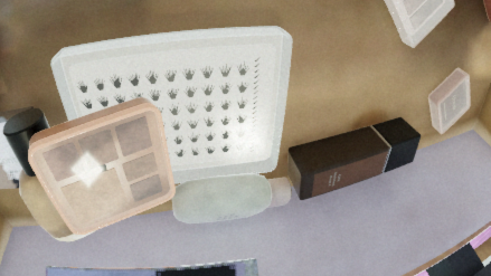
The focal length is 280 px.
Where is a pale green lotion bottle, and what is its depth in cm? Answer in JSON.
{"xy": [199, 209], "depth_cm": 17.3}
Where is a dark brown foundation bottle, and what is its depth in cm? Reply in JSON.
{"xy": [369, 152], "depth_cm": 18.1}
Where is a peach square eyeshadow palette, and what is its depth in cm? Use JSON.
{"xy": [112, 144], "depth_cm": 13.9}
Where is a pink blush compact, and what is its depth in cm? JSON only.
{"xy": [455, 87], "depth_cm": 17.7}
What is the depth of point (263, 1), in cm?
14.3
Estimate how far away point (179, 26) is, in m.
0.146
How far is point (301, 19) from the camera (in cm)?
15.1
